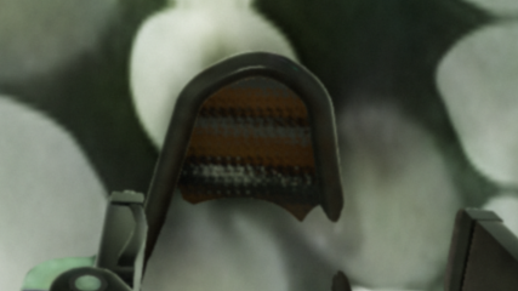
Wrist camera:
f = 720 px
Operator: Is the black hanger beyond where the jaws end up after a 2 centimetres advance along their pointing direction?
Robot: yep
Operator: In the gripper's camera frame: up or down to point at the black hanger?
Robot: Up, in its own frame.
